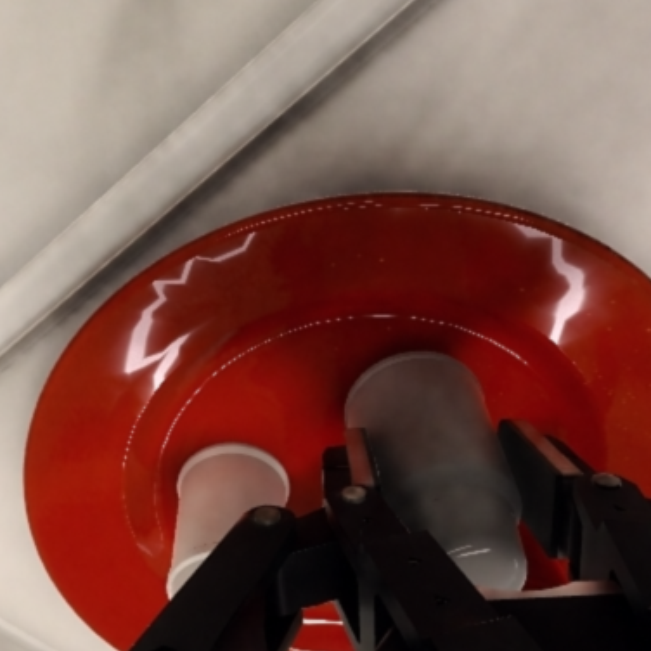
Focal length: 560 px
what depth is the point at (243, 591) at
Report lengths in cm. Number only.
9.0
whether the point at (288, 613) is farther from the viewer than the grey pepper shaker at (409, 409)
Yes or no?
no
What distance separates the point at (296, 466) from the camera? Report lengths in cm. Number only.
22.0
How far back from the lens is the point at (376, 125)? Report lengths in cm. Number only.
16.9
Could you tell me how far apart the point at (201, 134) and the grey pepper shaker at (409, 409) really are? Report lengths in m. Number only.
0.092
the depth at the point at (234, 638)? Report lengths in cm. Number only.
8.6
